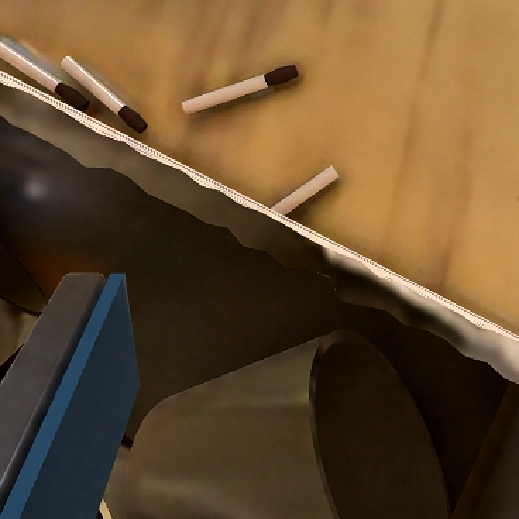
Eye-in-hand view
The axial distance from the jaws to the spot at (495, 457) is 14.6 cm.
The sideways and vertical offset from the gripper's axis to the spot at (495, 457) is 3.7 cm right and 15.5 cm down.
